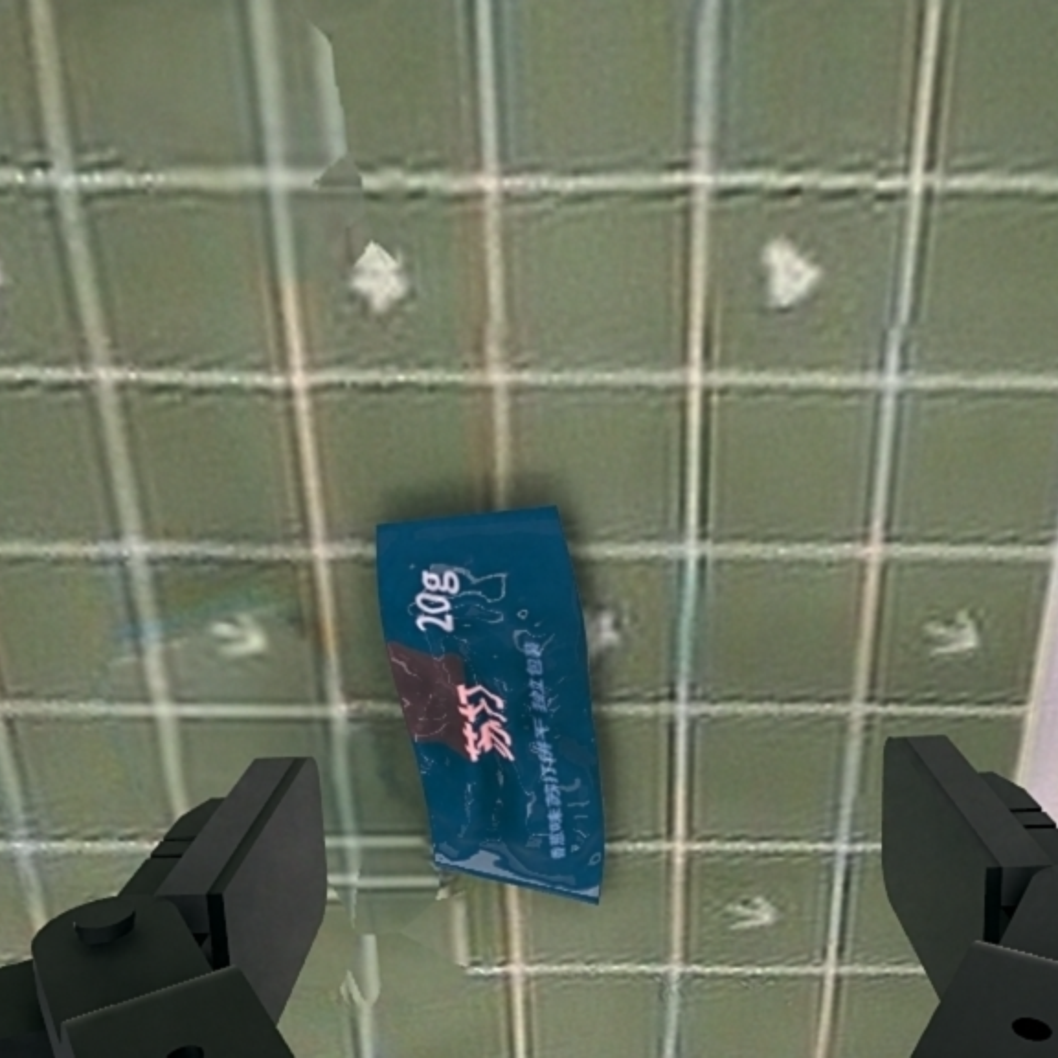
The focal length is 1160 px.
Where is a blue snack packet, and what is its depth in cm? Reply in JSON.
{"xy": [500, 774], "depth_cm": 33.1}
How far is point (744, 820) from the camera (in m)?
0.35
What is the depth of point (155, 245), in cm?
27.8
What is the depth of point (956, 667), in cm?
32.9
